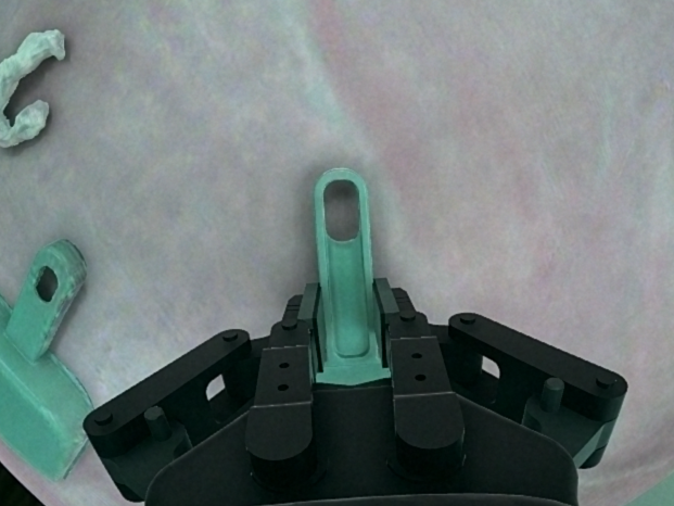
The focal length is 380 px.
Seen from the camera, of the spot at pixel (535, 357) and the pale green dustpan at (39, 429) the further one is the pale green dustpan at (39, 429).
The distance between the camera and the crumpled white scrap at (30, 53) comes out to 123 mm.
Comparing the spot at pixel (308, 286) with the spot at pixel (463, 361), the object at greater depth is the spot at pixel (308, 286).
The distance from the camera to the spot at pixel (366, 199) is 142 mm.
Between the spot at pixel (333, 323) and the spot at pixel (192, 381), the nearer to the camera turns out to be the spot at pixel (192, 381).
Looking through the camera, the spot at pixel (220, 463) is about 64 mm away.
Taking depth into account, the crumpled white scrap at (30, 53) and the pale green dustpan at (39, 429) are 215 mm apart.
